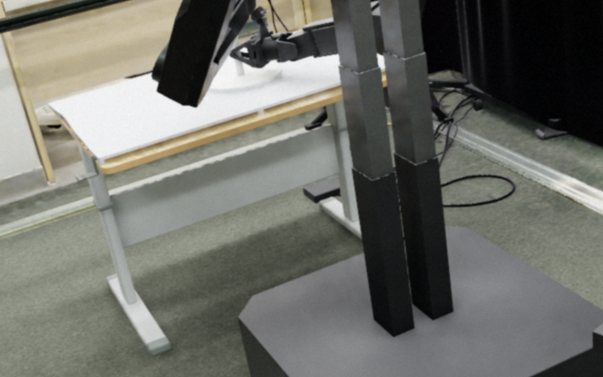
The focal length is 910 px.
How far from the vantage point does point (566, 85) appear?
3.092 metres

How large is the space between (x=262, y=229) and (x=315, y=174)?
302 mm

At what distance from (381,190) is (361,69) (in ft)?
0.775

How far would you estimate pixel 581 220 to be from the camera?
2627 mm

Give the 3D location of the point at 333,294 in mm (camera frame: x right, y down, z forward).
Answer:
(71, 235, 2013)

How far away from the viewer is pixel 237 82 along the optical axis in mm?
2277

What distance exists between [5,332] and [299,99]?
1102 mm

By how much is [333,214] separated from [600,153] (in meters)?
0.907

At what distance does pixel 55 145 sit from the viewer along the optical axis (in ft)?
12.795

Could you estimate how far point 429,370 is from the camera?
1.717 metres

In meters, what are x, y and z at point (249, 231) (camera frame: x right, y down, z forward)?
(-0.164, 0.137, 2.889)

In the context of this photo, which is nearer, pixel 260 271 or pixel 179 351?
pixel 179 351

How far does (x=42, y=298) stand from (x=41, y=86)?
103.2cm

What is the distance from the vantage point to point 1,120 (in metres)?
3.347

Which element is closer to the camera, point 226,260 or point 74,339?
point 74,339

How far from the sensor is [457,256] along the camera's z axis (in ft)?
6.816

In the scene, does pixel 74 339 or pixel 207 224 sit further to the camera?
pixel 207 224

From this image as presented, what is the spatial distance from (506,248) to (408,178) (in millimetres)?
894

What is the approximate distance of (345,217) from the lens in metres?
2.814

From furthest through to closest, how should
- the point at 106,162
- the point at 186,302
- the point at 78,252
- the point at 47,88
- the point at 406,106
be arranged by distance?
the point at 47,88 > the point at 78,252 > the point at 186,302 > the point at 106,162 > the point at 406,106

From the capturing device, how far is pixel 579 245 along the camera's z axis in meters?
2.507

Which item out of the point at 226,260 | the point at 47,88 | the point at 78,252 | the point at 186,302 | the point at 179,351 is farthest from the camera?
the point at 47,88

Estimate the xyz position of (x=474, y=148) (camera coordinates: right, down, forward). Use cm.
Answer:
(59.1, -13.7, 314.7)
